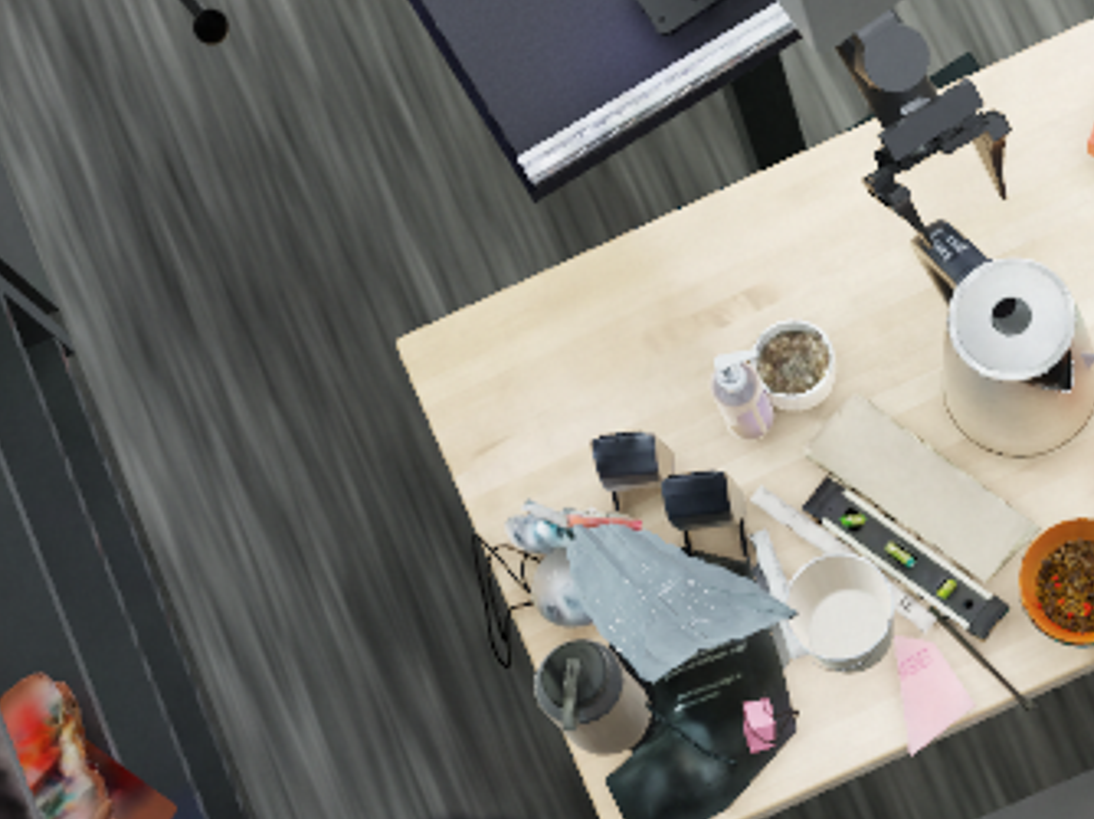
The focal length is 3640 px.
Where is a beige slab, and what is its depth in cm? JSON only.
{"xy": [954, 499], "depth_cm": 353.1}
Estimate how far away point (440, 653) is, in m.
4.603
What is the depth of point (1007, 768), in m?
4.481
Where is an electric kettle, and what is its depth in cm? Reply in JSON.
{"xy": [1017, 361], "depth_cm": 333.9}
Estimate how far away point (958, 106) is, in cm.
307.2
